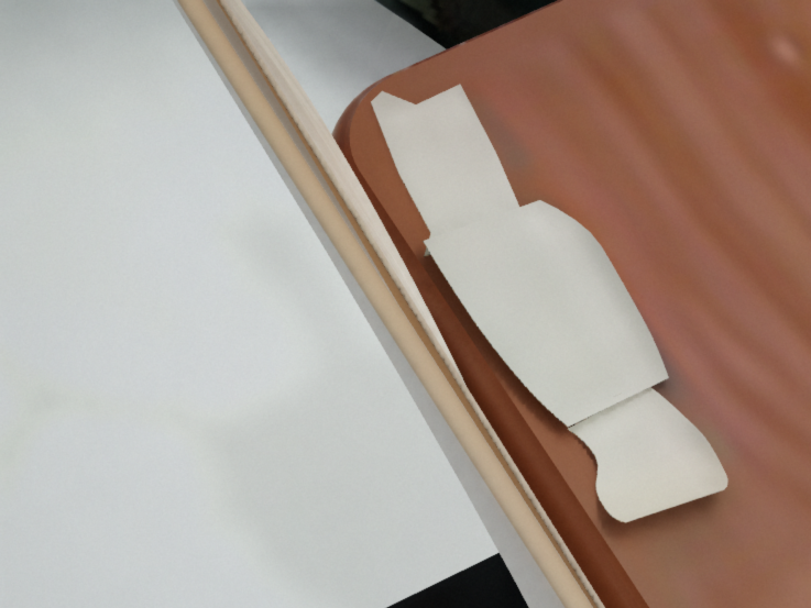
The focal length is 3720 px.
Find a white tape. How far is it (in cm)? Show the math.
Position in the image: (590, 339)
Edge pixels: (486, 338), (605, 252)
Apparent size = √((605 − 486)² + (338 − 252)²) = 147 px
Real size ≈ 3.1 cm
Distance = focal length × real size ÷ apparent size = 3720 × 3.1 ÷ 147 = 78.4 cm
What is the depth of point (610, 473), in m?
0.719
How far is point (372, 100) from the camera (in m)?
0.763
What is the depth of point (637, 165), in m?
0.758
